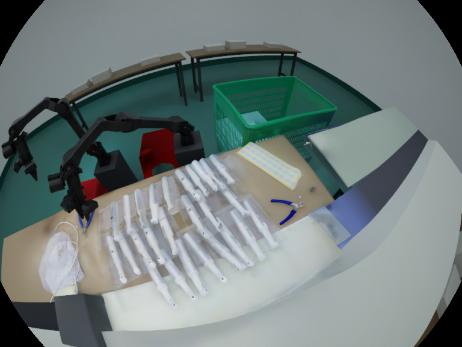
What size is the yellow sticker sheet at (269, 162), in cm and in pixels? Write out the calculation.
True span ~ 29.1 cm
Endpoints: (244, 146), (298, 181)
Apparent span = sqrt((298 - 244)**2 + (181 - 146)**2) = 64 px
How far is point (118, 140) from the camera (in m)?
1.980
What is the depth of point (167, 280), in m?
0.448
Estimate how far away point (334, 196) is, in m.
1.420
